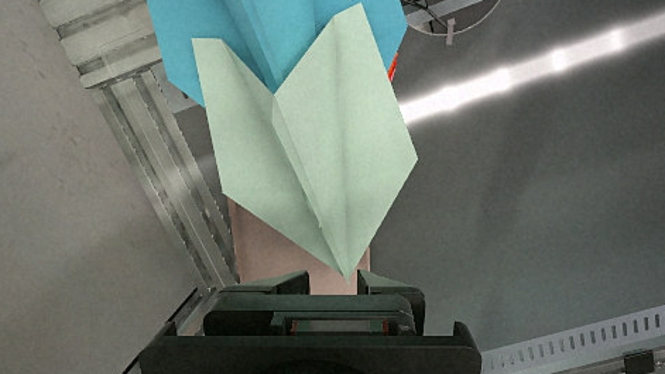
Forward gap along the gripper's axis between gripper tips and the mint paper plane located at column 331, row 130? Tell me briefly.
=> Around 1.8 inches to go.
How far should the end effector advance along its axis to be level with point column 81, row 284? Tell me briefly.
=> Around 1.8 inches forward.
how far do my fingers have to go to hit point column 81, row 210, each way
Answer in a sentence.
=> Shift 7.7 inches left, 0.7 inches up and 3.1 inches forward.
By how much should the gripper move forward to bring its tips level with point column 274, row 69? Tell me briefly.
=> About 0.3 inches, forward only.
Compute the up-down displacement of the mint paper plane located at column 331, row 130 from the gripper's pointing axis in the gripper's own frame. Tell me briefly.
=> Should be 3.2 inches up.
